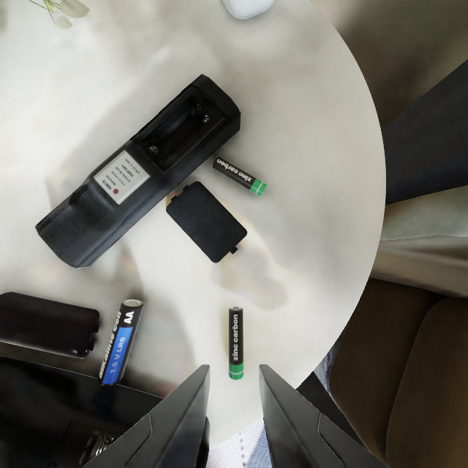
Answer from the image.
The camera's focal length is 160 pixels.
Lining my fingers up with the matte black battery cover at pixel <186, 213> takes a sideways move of 3.6 cm left.
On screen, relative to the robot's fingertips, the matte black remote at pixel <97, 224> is higher.
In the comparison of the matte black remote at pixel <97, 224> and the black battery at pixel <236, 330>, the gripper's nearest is the black battery.
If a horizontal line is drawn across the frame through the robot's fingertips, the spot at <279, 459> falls below it.
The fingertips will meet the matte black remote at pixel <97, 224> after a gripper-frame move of 9.0 cm left, 7.4 cm up and 2.7 cm forward.
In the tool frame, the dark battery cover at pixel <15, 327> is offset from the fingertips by 14.5 cm left, 0.5 cm up and 2.8 cm forward.
